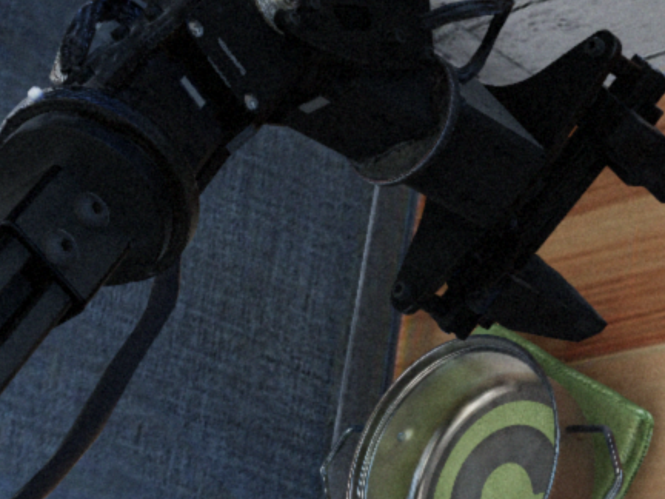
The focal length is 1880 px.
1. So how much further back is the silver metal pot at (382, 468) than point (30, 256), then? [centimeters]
The silver metal pot at (382, 468) sits deeper in the scene than point (30, 256), by 31.7 centimetres.
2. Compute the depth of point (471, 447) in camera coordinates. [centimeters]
From the viewpoint of this photo, point (471, 447) is 69.9 centimetres away.
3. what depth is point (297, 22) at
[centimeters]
As far as I can tell, point (297, 22) is 46.1 centimetres from the camera.
